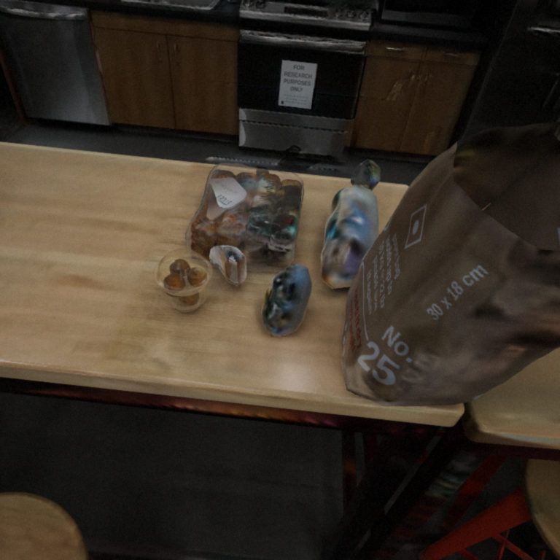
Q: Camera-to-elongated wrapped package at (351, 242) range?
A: 71 cm
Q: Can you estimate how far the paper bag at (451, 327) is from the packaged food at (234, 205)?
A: 44 cm
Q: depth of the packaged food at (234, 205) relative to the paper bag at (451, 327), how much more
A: 32 cm
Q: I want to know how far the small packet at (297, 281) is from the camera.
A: 63 cm
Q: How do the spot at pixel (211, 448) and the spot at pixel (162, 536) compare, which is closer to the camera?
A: The spot at pixel (162, 536)
